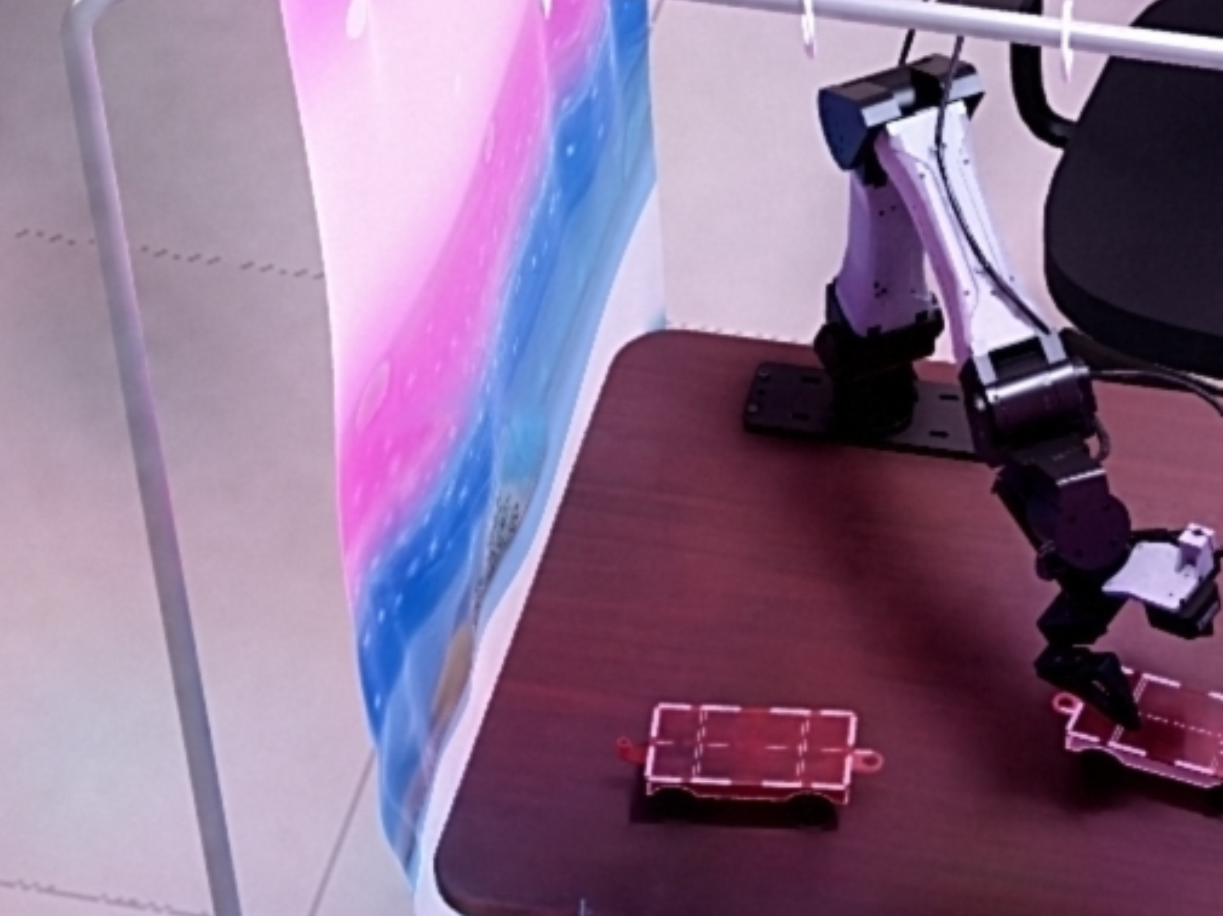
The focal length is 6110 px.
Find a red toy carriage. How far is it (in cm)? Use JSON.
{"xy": [701, 762], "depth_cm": 448.4}
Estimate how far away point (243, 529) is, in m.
5.76
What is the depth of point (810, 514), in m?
4.70
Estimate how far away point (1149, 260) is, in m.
5.22
